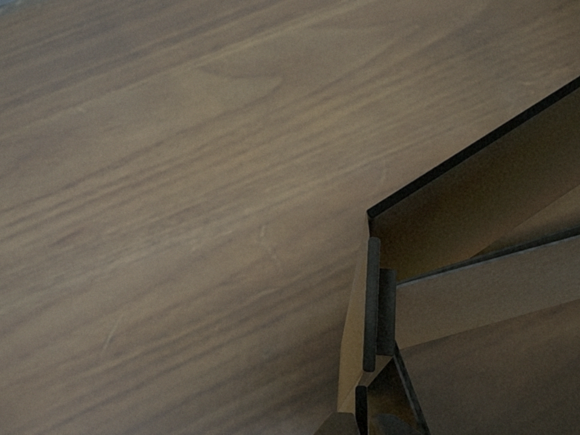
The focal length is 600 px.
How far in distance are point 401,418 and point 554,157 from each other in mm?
94

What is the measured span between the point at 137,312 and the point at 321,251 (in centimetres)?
8.0

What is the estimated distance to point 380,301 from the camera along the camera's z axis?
0.403ft

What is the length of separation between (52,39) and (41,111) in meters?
0.040

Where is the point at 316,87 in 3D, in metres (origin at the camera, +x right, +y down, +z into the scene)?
(0.012, -0.060, 0.276)

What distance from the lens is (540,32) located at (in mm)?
284

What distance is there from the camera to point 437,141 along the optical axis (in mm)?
266

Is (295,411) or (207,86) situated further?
(207,86)

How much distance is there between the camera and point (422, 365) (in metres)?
0.234

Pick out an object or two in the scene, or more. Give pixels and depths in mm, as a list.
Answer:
- interlocking flat panels (412, 262): 183 mm

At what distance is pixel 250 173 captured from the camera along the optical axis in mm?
263

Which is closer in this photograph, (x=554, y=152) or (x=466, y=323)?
(x=554, y=152)

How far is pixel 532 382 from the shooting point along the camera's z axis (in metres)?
0.231

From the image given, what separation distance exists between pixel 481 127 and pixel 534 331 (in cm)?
9.2

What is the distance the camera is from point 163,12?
0.960 feet

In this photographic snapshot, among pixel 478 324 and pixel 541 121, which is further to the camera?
pixel 478 324

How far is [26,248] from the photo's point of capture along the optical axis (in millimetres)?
253

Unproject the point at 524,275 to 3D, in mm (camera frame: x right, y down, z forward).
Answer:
(59, 14, 150)
